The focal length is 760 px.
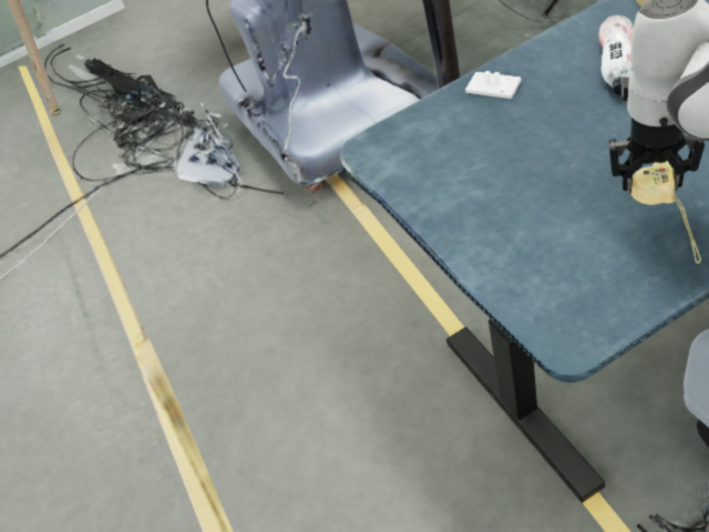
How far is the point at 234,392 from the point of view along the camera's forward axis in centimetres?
218.8

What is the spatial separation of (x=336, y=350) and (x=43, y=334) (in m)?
1.009

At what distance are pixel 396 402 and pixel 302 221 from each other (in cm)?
78.7

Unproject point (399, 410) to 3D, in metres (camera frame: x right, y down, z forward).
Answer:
(0.119, 0.385, 2.034)

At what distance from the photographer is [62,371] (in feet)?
7.808

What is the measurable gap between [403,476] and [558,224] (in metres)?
0.868

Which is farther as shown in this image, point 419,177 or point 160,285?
point 160,285

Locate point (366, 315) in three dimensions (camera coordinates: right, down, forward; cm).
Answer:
(3.4, 14.6, 226.1)

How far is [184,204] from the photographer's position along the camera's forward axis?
275.9cm

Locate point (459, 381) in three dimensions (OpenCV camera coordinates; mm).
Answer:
(281, 310, 2050)

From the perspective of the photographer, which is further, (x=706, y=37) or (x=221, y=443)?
(x=221, y=443)

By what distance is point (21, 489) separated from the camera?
7.014ft

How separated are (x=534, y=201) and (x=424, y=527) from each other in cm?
87.6

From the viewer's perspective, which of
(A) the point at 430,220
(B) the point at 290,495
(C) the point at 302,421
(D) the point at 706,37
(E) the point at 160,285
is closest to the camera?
(D) the point at 706,37

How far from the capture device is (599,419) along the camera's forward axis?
1896 millimetres

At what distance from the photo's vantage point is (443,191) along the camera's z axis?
1.443 m

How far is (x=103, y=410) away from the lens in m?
2.249

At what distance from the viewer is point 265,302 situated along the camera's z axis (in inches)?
93.69

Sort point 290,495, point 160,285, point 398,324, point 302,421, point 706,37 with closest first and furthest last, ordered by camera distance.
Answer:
point 706,37
point 290,495
point 302,421
point 398,324
point 160,285

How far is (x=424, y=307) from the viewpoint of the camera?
223.2 centimetres

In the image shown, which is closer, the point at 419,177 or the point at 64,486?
the point at 419,177

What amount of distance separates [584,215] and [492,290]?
0.729 ft

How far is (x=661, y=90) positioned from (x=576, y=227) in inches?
12.59
